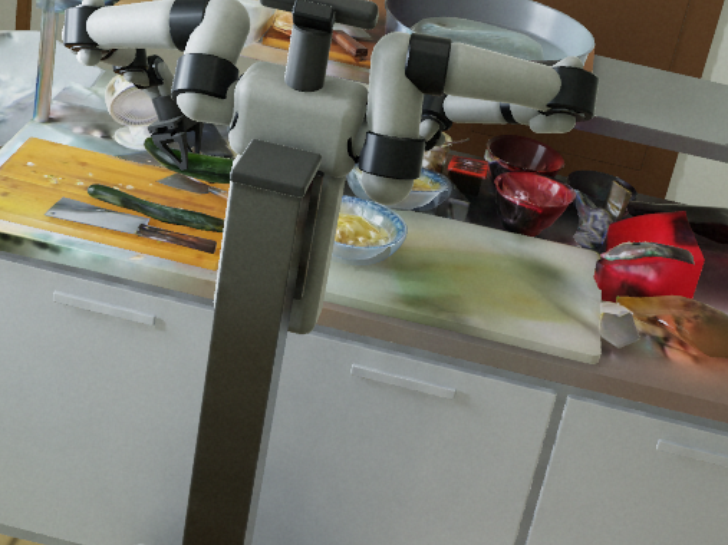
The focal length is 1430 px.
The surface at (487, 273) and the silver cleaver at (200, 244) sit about 0.56 meters from each other.
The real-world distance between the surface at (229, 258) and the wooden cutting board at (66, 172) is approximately 0.88 meters.
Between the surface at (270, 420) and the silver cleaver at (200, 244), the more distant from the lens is the silver cleaver at (200, 244).
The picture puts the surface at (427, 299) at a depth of 2.65 meters.
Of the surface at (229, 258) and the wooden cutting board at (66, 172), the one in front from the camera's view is the surface at (229, 258).
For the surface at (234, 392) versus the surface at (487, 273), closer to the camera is the surface at (234, 392).
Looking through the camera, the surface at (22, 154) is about 2.90 meters away.
